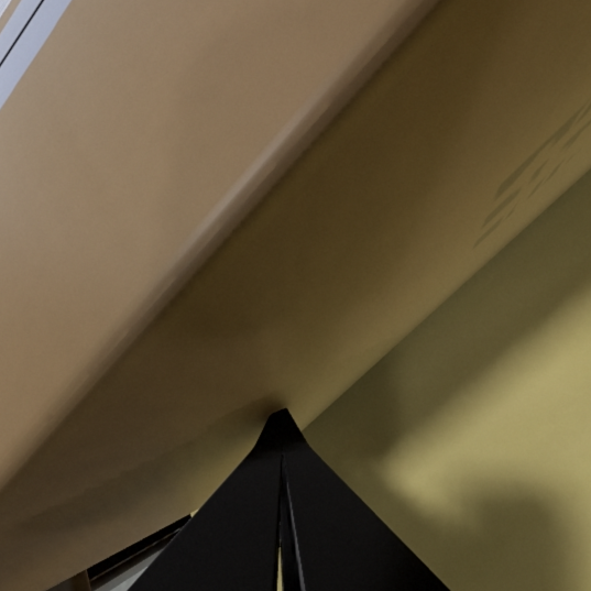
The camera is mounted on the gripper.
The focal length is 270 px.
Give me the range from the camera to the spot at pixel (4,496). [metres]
0.034
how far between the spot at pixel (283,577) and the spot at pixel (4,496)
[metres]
0.069
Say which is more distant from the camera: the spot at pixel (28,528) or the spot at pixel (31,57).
spot at pixel (31,57)
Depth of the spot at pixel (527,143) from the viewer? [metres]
0.073
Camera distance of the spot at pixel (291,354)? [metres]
0.067
